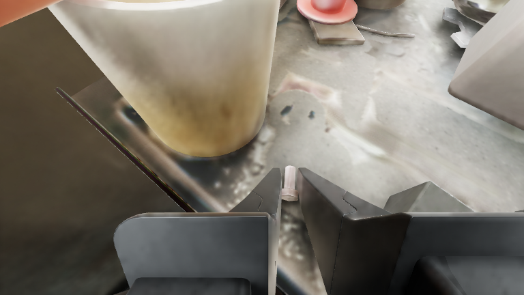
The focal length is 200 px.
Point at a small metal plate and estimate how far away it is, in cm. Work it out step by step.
Location: (343, 35)
Endpoints: (312, 31), (360, 33)
Size in the image = √((360 − 312)² + (33 − 31)²) = 48 px
Actual size ≈ 4.1 cm
Distance = focal length × actual size / size in the image = 200 × 4.1 / 48 = 17.1 cm
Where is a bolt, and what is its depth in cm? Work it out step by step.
Location: (289, 172)
Endpoints: (289, 166), (289, 200)
Size in the image = 200 − 166 = 34 px
Actual size ≈ 1.9 cm
Distance = focal length × actual size / size in the image = 200 × 1.9 / 34 = 11.2 cm
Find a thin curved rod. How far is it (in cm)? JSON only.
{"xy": [367, 30], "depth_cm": 18.0}
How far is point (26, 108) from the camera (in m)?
0.201
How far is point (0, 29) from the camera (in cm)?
15.9
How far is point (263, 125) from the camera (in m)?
0.134
